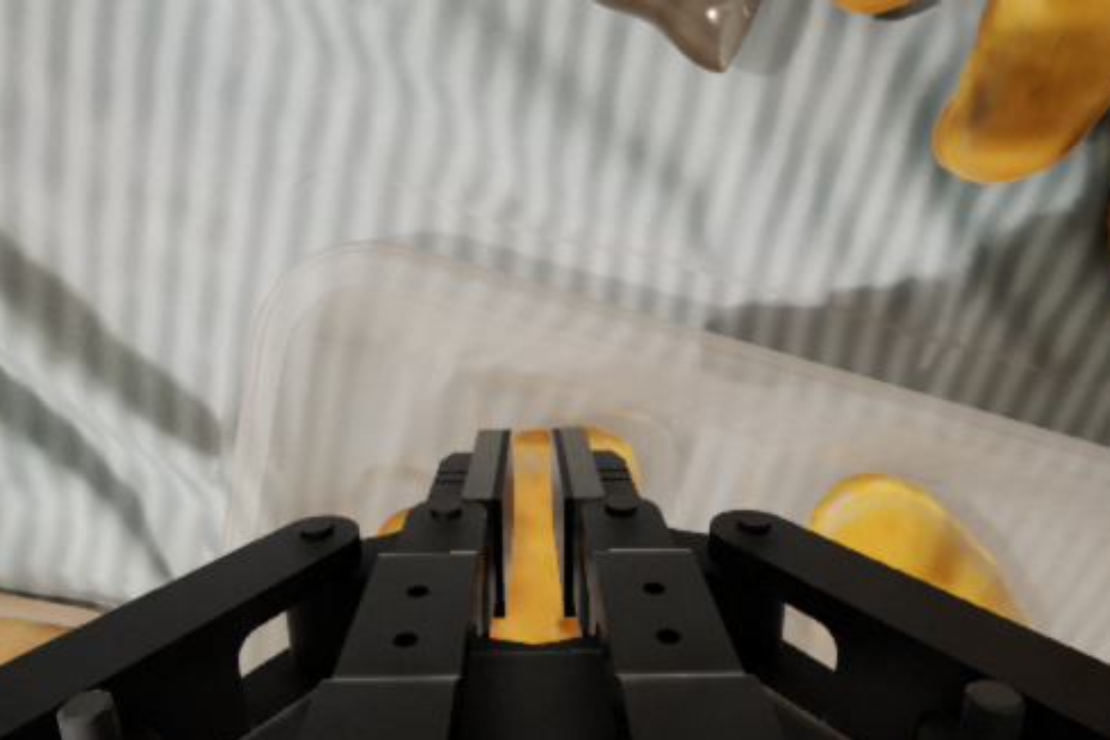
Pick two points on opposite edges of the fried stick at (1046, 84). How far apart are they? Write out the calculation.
Real size ≈ 3.5 cm
Endpoints: (969, 52), (1104, 109)
Size in pixels = √((1104 − 969)² + (109 − 52)²) = 147 px
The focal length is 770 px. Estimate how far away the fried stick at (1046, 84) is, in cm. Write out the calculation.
Distance = focal length × real size ÷ size in pixels = 770 × 3.5 ÷ 147 = 18.3 cm
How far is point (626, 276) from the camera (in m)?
0.236
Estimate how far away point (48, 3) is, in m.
0.209
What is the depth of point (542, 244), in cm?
22.9
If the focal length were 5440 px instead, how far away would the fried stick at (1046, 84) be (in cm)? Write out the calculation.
Distance = focal length × real size ÷ size in pixels = 5440 × 3.5 ÷ 147 = 129.5 cm
